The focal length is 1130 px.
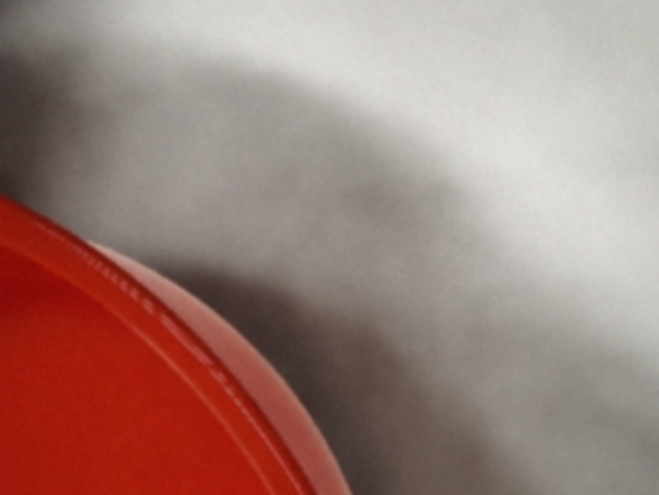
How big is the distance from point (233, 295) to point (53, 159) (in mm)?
44

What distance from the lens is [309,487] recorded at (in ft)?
0.461

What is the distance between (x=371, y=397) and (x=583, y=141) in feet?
0.194

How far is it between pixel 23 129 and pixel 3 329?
0.039m

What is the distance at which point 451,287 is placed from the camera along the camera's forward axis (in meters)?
0.189

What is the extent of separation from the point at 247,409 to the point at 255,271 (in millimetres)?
65

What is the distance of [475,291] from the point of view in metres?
0.188

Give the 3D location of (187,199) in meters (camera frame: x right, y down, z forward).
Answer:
(-0.026, -0.009, 0.207)

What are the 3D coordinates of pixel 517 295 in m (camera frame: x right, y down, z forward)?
(0.031, 0.008, 0.185)

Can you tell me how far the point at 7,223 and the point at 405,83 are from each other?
6.9 centimetres

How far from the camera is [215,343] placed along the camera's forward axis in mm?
161

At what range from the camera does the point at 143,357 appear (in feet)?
0.698

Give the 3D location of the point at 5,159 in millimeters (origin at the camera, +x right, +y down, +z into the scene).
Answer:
(-62, -17, 222)

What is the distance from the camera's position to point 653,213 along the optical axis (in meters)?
0.173

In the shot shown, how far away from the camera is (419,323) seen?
19.3 centimetres

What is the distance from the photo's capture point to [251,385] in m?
0.159

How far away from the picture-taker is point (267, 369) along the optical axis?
0.175m

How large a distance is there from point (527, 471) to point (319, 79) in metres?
0.075
